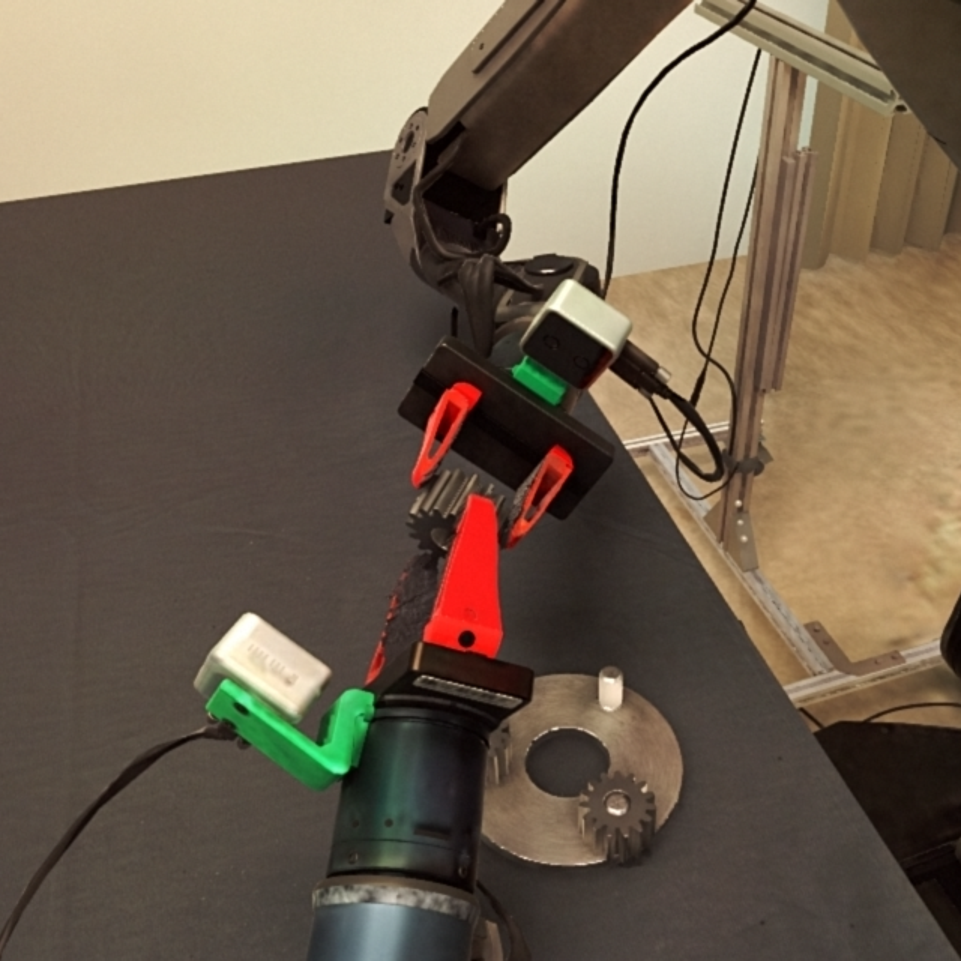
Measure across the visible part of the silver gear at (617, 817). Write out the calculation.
Real span ≈ 4.4 cm
Endpoints: (617, 770), (617, 854)
Span in pixels = 854 - 770 = 84 px
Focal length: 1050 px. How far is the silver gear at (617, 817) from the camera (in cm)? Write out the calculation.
Depth = focal length · real span / span in pixels = 1050 · 4.4 / 84 = 55.0 cm
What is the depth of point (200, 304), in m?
1.107
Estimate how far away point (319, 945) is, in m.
0.366
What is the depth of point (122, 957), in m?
0.546
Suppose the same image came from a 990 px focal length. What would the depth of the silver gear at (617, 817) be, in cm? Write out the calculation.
Depth = focal length · real span / span in pixels = 990 · 4.4 / 84 = 51.9 cm
